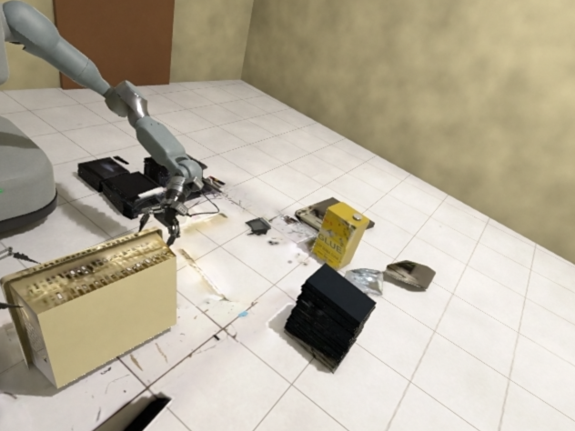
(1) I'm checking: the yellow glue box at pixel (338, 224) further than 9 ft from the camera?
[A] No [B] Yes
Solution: [A] No
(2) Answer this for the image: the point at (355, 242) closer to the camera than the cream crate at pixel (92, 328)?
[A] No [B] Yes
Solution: [A] No
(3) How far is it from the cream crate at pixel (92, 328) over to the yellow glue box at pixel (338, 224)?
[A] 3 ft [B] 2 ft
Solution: [A] 3 ft
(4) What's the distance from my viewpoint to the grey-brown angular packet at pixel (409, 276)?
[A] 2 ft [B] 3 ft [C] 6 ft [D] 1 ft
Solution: [C] 6 ft
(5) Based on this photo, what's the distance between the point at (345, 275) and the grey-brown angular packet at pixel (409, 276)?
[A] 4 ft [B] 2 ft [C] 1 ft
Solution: [C] 1 ft
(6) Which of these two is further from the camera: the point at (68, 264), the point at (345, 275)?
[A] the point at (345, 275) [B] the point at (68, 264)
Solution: [A] the point at (345, 275)
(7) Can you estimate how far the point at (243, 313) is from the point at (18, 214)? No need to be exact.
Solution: 3 ft
